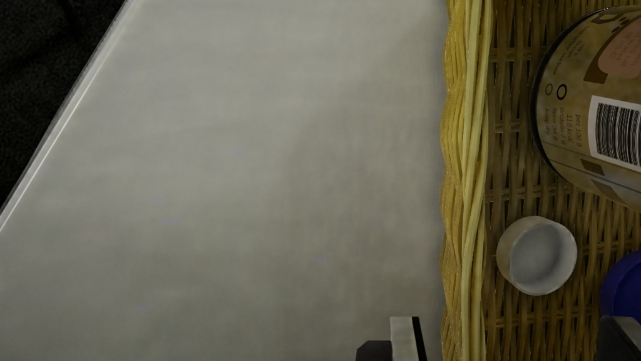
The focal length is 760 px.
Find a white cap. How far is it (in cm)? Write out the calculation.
Position in the image: (548, 252)
Opposite edges: (506, 230), (567, 279)
Size in the image = √((567 − 506)² + (279 − 230)²) = 78 px
Physical size ≈ 3.1 cm
Depth = focal length × physical size ÷ size in the image = 760 × 3.1 ÷ 78 = 30.2 cm
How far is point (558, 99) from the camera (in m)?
0.27
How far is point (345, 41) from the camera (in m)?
0.27
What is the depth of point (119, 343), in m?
0.28
